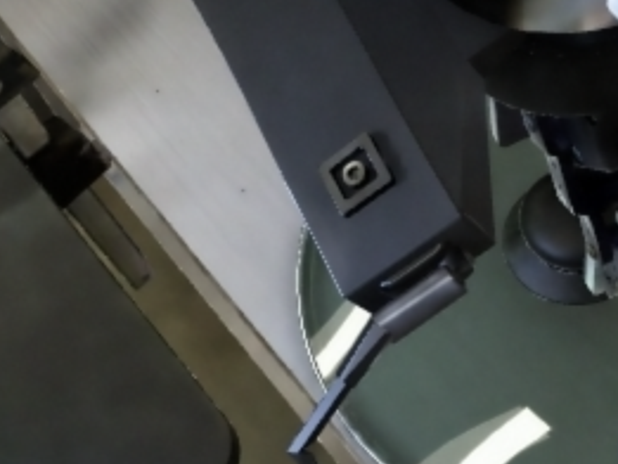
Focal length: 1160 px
camera depth of pixel (408, 211): 26.7 centimetres
pixel (53, 214) ↔ pixel (356, 31) distance: 27.5 centimetres
nearer to lens (pixel (398, 114) / pixel (53, 214)): Pixel (398, 114)
pixel (529, 62) to pixel (408, 211) dist: 6.8 centimetres
greater camera distance (pixel (529, 62), pixel (465, 211)): Pixel (529, 62)
pixel (420, 249) depth value: 26.5 centimetres
pixel (398, 114) / pixel (465, 211) distance: 2.9 centimetres
